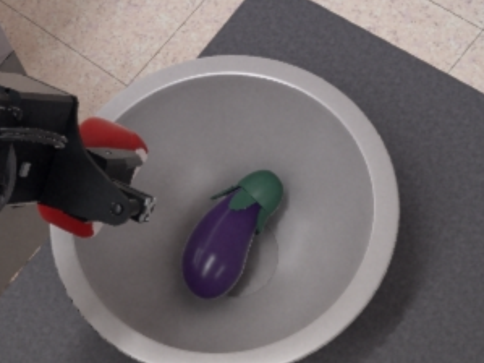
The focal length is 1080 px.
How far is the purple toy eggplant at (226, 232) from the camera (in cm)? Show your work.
Physical span ~ 7.6 cm
Edges: (193, 294), (261, 170)
Span in the image = sqrt((261 - 193)**2 + (294 - 170)**2) = 141 px
Depth = focal length * physical span / span in the image = 1080 * 7.6 / 141 = 58.2 cm
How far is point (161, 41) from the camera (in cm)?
135.1
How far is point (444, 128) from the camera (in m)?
0.60
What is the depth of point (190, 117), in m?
0.58
